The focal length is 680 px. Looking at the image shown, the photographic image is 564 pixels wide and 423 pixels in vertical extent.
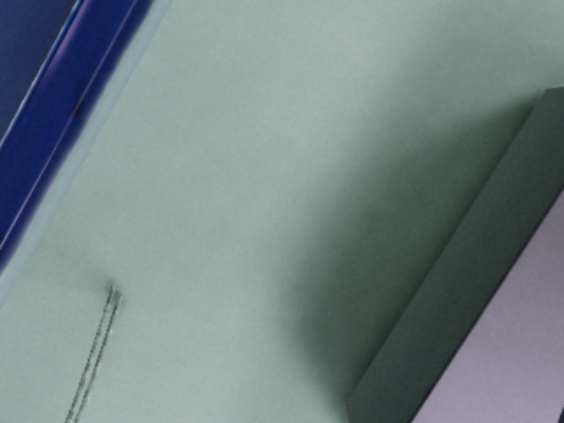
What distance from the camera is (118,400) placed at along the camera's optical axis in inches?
37.62

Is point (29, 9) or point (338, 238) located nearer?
point (29, 9)

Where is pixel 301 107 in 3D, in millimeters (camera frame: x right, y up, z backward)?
(25, 139, -904)

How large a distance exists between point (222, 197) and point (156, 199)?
0.09 metres

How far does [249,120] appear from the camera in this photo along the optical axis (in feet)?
2.97

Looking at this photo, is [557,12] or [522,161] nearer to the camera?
[522,161]

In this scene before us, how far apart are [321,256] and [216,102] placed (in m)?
0.25

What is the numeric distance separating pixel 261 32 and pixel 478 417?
0.53 m

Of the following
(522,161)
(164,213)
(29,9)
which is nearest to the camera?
(29,9)

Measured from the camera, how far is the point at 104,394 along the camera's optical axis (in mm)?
954

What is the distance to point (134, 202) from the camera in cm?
91.9

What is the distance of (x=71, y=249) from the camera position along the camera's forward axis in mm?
927

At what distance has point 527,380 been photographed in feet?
2.28

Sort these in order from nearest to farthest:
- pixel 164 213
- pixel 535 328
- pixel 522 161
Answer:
1. pixel 535 328
2. pixel 522 161
3. pixel 164 213

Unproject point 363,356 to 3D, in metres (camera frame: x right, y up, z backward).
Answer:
(0.111, -0.199, -0.949)

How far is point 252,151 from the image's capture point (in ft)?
2.99

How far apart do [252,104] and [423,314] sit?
13.63 inches

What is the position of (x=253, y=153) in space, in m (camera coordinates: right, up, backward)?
(-0.038, 0.078, -0.911)

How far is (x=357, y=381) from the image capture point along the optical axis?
0.95 metres

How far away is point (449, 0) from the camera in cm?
88.8

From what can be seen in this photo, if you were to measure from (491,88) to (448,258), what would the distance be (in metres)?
0.23

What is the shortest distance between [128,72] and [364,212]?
2.445ft

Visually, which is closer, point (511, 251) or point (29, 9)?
point (29, 9)
